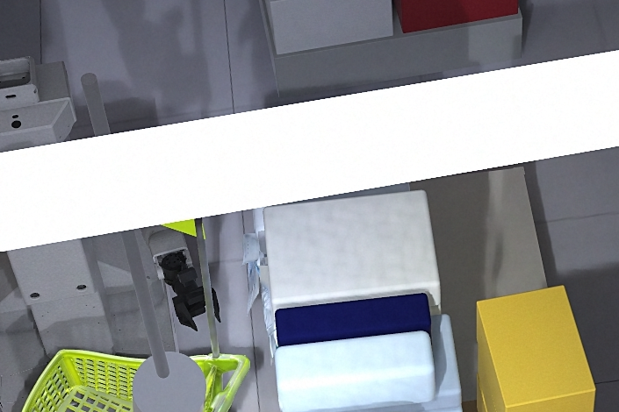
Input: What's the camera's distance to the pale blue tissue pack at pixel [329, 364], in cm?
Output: 438
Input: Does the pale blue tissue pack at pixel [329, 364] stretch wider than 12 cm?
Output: yes
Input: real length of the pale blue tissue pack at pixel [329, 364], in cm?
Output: 36
